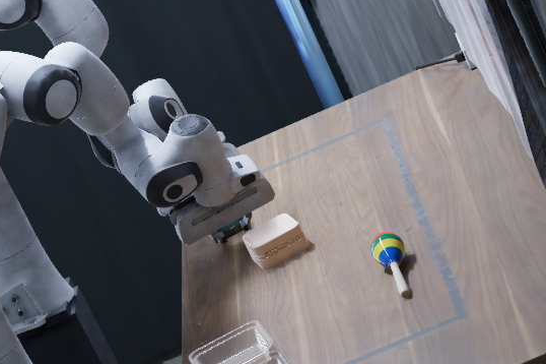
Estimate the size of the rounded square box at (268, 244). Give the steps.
Physical size ≈ 10.9 cm
Opposite edges: (250, 254), (300, 227)
Apparent size = √((300 - 250)² + (254 - 227)²) = 57 px
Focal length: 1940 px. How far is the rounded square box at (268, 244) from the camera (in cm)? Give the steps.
Depth = focal length × physical size / apparent size = 1940 × 10.9 / 57 = 371.0 cm
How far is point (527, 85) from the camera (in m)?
3.99
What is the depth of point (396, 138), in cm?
386.7
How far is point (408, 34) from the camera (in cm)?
535.4
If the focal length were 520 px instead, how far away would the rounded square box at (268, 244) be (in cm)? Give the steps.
Depth = focal length × physical size / apparent size = 520 × 10.9 / 57 = 99.4 cm
